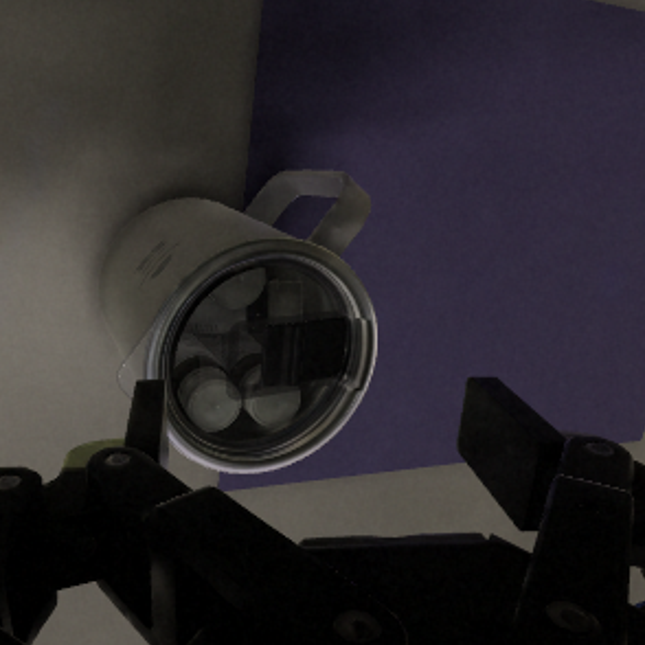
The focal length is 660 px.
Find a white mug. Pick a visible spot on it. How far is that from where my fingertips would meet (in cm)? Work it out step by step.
Where the fingertips would meet: at (310, 398), depth ≈ 17.6 cm
White mug: at (145, 284), depth ≈ 23.1 cm
Ahead = object depth - fingertip depth = 23.1 - 17.6 = 5.5 cm
Right of the fingertips ≈ -5.1 cm
Down from the fingertips ≈ -3.9 cm
Distance = sqrt(ahead^2 + right^2 + down^2) = sqrt(5.5^2 + (-5.1)^2 + (-3.9)^2) = 8.5 cm
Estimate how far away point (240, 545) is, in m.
0.090
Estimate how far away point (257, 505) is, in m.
0.383
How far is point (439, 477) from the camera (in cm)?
42.8
